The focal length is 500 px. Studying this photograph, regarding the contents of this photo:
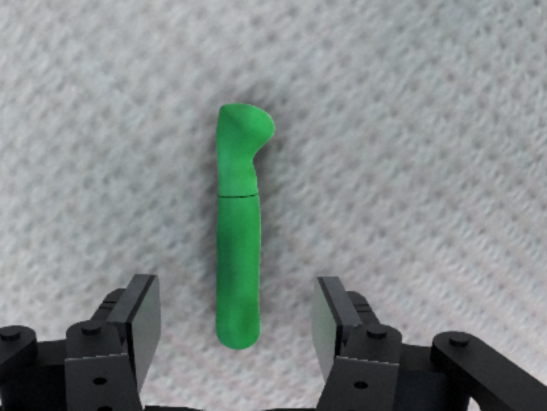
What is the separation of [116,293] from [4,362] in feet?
0.175

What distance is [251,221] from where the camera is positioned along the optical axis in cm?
15.3

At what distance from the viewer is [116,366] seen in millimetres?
84

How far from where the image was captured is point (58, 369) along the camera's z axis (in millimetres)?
100

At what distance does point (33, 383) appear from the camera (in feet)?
0.324

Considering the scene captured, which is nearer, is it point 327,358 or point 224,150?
point 327,358

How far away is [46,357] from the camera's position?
0.102 meters

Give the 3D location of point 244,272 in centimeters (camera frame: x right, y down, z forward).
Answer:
(-0.9, 2.1, 15.6)

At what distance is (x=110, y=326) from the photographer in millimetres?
110

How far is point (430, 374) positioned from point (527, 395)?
2.5cm

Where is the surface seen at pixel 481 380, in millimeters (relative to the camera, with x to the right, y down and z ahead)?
(41, 35, 90)

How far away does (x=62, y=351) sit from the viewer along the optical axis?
0.106 meters

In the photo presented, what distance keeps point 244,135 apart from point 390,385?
0.086 meters

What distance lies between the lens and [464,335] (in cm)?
10.6

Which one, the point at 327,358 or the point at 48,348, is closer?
the point at 48,348

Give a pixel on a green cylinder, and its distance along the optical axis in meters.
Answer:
[241, 279], 0.156 meters

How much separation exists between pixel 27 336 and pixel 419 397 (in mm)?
89
